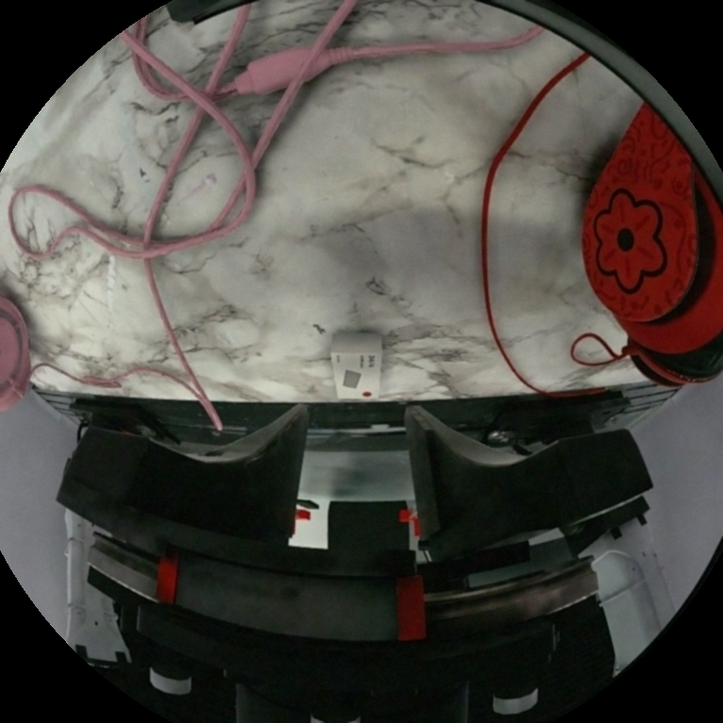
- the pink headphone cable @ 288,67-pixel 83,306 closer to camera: The pink headphone cable @ 288,67
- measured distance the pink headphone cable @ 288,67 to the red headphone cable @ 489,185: 90 mm
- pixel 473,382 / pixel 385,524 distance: 1448 mm
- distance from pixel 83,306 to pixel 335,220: 213 mm
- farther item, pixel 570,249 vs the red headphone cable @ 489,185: Pixel 570,249
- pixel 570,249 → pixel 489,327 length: 73 mm
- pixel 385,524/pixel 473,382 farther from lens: Pixel 385,524
